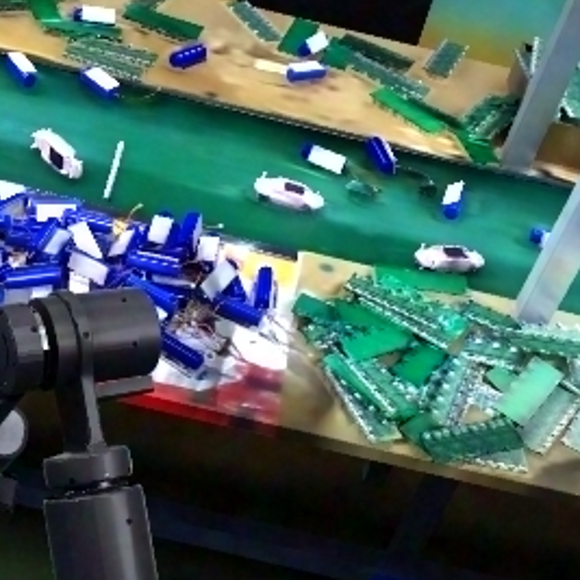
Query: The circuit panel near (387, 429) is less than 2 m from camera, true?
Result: Yes.
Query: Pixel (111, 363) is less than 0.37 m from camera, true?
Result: No.
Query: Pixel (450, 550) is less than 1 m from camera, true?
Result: No.
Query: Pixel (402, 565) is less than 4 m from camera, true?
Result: Yes.
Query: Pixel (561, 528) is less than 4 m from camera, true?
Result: Yes.
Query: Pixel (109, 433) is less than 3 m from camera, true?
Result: Yes.
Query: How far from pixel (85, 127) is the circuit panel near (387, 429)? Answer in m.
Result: 0.65 m.
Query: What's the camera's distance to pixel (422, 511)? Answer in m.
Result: 1.75 m.
